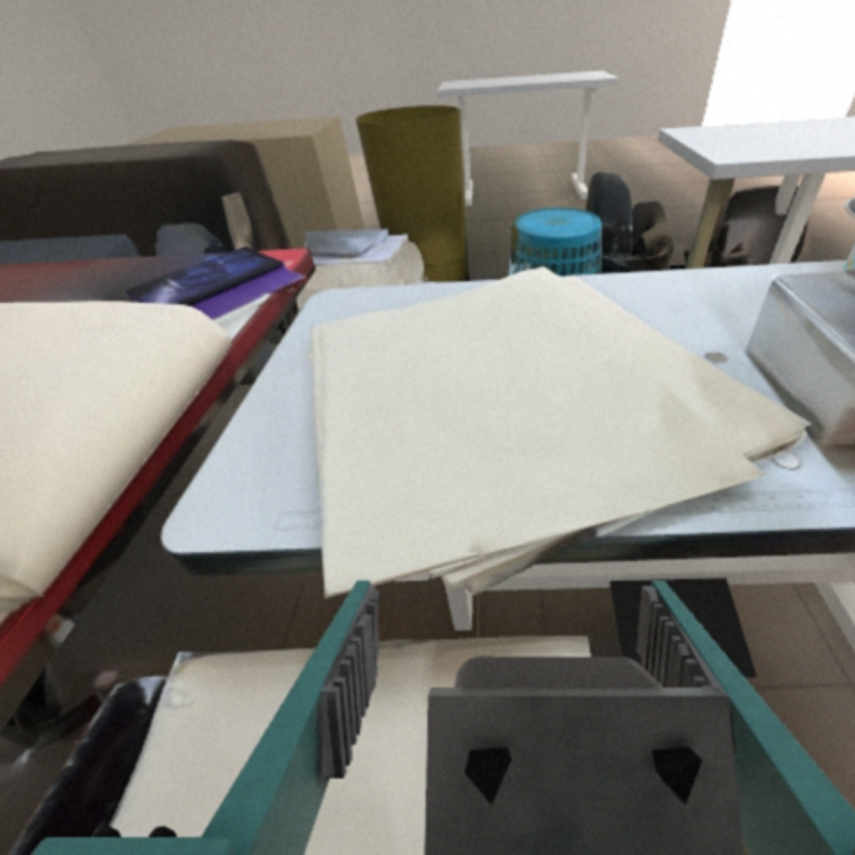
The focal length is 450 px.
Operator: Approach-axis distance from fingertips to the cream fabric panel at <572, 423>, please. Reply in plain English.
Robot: The fingertips would come level with the cream fabric panel at <572, 423> after a forward move of 330 mm.
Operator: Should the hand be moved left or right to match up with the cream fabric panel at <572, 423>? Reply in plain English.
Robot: To grasp the cream fabric panel at <572, 423>, the jaws have to slide right.
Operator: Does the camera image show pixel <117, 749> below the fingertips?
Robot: Yes.
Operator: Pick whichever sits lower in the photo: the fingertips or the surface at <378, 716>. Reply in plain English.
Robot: The surface at <378, 716> is lower in the photo.
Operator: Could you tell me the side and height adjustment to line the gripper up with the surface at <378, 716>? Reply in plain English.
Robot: The horizontal and vertical correction to target the surface at <378, 716> is 102 mm left and 255 mm down.
